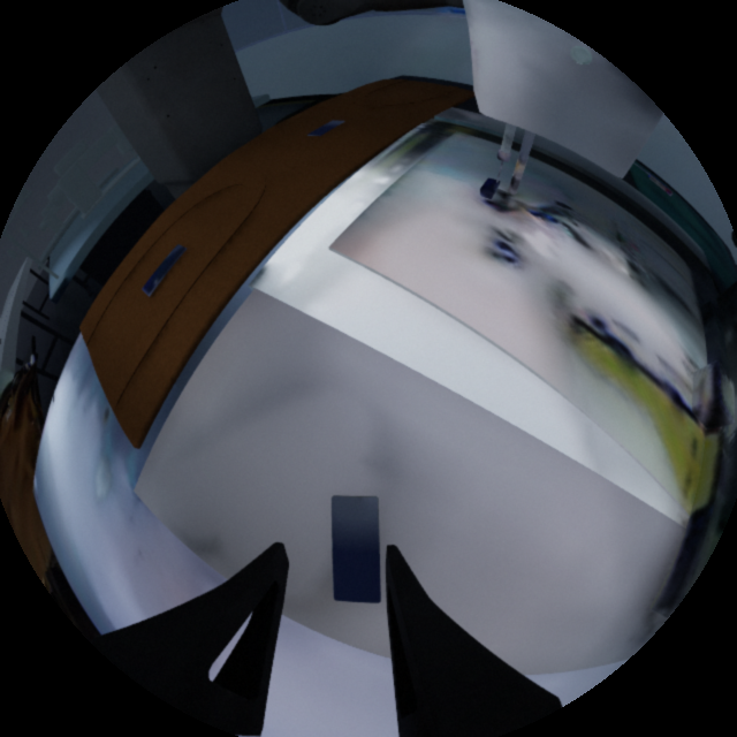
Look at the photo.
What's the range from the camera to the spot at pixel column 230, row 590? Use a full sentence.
The distance from the camera to the spot at pixel column 230, row 590 is 4.6 cm.
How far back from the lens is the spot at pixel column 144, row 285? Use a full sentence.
The range from the camera to the spot at pixel column 144, row 285 is 19.5 cm.
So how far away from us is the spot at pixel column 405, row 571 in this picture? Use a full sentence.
The spot at pixel column 405, row 571 has a depth from the camera of 6.0 cm.
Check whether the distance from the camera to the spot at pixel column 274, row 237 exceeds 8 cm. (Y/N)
Y
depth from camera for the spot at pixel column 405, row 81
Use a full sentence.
The spot at pixel column 405, row 81 lies at roughly 36.0 cm from the camera.
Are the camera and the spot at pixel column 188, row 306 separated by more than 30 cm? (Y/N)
N
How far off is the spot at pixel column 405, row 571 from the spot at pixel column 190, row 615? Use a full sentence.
The spot at pixel column 190, row 615 and the spot at pixel column 405, row 571 sit about 5.8 cm from each other.
